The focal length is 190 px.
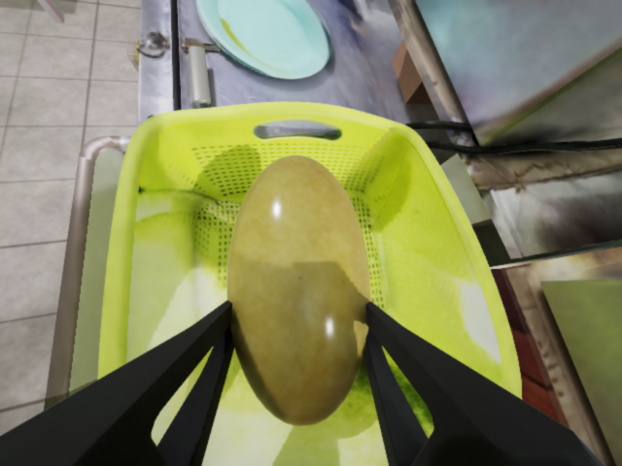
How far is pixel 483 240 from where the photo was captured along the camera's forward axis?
299 millimetres

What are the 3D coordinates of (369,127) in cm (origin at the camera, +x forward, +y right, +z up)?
(18.3, 5.6, 10.1)

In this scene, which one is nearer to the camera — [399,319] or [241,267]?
[241,267]

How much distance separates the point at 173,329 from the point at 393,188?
260 millimetres

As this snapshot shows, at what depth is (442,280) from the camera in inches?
6.98

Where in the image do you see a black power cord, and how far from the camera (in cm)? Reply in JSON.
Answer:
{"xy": [454, 125], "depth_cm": 19.6}

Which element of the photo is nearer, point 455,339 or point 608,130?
point 455,339

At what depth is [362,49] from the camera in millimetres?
362

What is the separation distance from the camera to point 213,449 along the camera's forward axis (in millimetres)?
124

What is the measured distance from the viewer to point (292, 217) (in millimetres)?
92

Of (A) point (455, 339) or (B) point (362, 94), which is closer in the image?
(A) point (455, 339)

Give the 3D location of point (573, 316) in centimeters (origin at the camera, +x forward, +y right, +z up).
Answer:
(12.9, 17.7, -5.6)

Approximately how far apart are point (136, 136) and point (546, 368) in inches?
13.79

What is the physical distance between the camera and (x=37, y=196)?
0.945 m

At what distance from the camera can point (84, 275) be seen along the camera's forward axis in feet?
0.527

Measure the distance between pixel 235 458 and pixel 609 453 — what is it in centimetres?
25.0

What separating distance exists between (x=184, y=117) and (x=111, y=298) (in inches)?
5.51

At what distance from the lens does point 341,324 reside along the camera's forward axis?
0.285ft
